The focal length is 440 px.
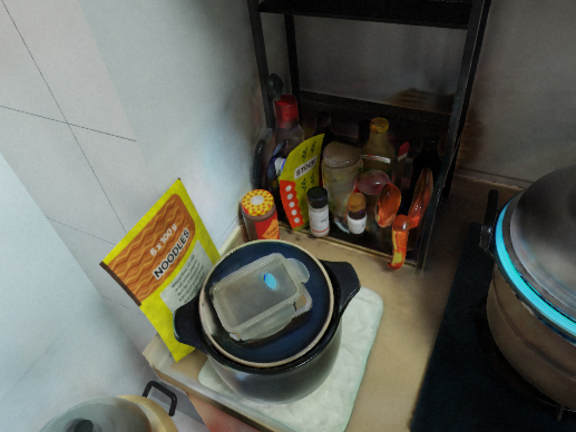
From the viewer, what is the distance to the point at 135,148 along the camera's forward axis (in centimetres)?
59.6

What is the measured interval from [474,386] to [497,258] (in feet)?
0.82

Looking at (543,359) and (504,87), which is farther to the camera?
(504,87)

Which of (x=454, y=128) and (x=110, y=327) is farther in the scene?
(x=110, y=327)

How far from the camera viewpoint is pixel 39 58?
0.55m

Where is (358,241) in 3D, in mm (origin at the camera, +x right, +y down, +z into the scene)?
(138, 49, 884)

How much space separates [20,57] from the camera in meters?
0.57

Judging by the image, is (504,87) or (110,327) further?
(110,327)

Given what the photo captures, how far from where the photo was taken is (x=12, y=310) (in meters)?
0.94

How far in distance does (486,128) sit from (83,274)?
0.97 metres

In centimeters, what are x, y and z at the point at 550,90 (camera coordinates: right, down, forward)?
(43.5, -20.8, 74.6)

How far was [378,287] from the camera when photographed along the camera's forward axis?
829mm

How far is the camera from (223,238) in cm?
86.9

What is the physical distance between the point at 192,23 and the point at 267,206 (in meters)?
0.35

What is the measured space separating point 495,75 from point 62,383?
1214 millimetres

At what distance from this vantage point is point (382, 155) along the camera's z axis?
0.85 meters

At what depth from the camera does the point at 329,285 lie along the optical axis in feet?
2.18
